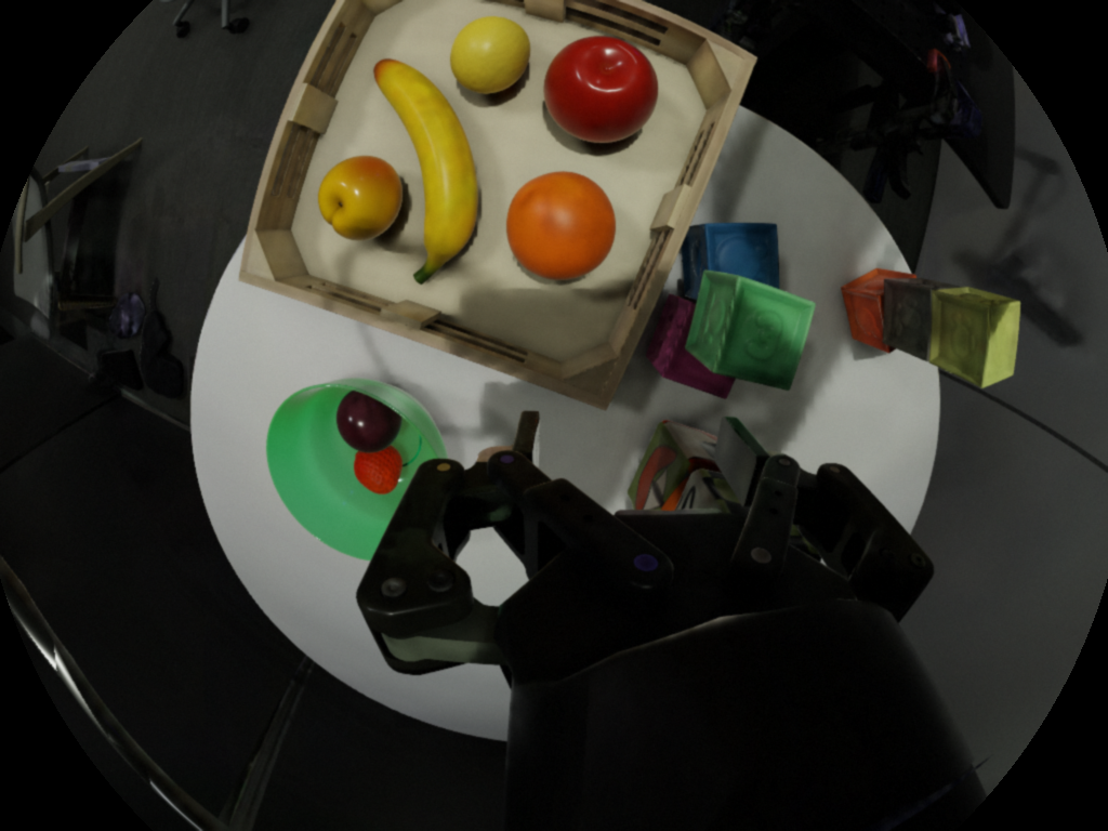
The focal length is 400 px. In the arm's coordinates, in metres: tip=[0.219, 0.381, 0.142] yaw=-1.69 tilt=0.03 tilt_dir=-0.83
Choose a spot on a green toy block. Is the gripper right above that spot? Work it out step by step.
Green toy block: pixel (728, 320)
Going straight down, the gripper lands at: (603, 365)
Offset right in the image ≈ 0.057 m
Offset up in the image ≈ 0.044 m
Image right, in the arm's axes = (cos(yaw), sin(yaw)) = (cos(-1.69), sin(-1.69)) = (-0.119, -0.993)
Image up, in the arm's axes = (-sin(yaw), cos(yaw)) = (0.993, -0.119)
Move = offset right × image right + offset up × image up = 0.057 × (-0.119, -0.993) + 0.044 × (0.993, -0.119) = (0.037, -0.062) m
New position = tip + move = (0.219, 0.381) + (0.037, -0.062) = (0.256, 0.319) m
Length of the move = √(0.037² + (-0.062)²) = 0.072 m
Lined up (within 0.02 m)? 0.072 ≥ 0.02, so no
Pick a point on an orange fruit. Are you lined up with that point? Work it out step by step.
Orange fruit: pixel (559, 232)
Going straight down, the gripper lands at: (603, 365)
Offset right in the image ≈ -0.031 m
Offset up in the image ≈ 0.083 m
Image right, in the arm's axes = (cos(yaw), sin(yaw)) = (cos(-1.69), sin(-1.69)) = (-0.119, -0.993)
Image up, in the arm's axes = (-sin(yaw), cos(yaw)) = (0.993, -0.119)
Move = offset right × image right + offset up × image up = -0.031 × (-0.119, -0.993) + 0.083 × (0.993, -0.119) = (0.086, 0.021) m
New position = tip + move = (0.219, 0.381) + (0.086, 0.021) = (0.305, 0.402) m
Length of the move = √(0.086² + 0.021²) = 0.089 m
Lined up (within 0.02 m)? 0.089 ≥ 0.02, so no
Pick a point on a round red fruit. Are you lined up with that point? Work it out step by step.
Round red fruit: pixel (593, 69)
Going straight down, the gripper lands at: (603, 365)
Offset right in the image ≈ -0.015 m
Offset up in the image ≈ 0.187 m
Image right, in the arm's axes = (cos(yaw), sin(yaw)) = (cos(-1.69), sin(-1.69)) = (-0.119, -0.993)
Image up, in the arm's axes = (-sin(yaw), cos(yaw)) = (0.993, -0.119)
Move = offset right × image right + offset up × image up = -0.015 × (-0.119, -0.993) + 0.187 × (0.993, -0.119) = (0.187, -0.007) m
New position = tip + move = (0.219, 0.381) + (0.187, -0.007) = (0.406, 0.374) m
Length of the move = √(0.187² + (-0.007)²) = 0.187 m
Lined up (within 0.02 m)? 0.187 ≥ 0.02, so no
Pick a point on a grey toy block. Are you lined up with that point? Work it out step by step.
Grey toy block: pixel (910, 310)
Going straight down, the gripper lands at: (603, 365)
Offset right in the image ≈ 0.230 m
Offset up in the image ≈ 0.070 m
Image right, in the arm's axes = (cos(yaw), sin(yaw)) = (cos(-1.69), sin(-1.69)) = (-0.119, -0.993)
Image up, in the arm's axes = (-sin(yaw), cos(yaw)) = (0.993, -0.119)
Move = offset right × image right + offset up × image up = 0.230 × (-0.119, -0.993) + 0.070 × (0.993, -0.119) = (0.042, -0.237) m
New position = tip + move = (0.219, 0.381) + (0.042, -0.237) = (0.261, 0.144) m
Length of the move = √(0.042² + (-0.237)²) = 0.241 m
Lined up (within 0.02 m)? 0.241 ≥ 0.02, so no
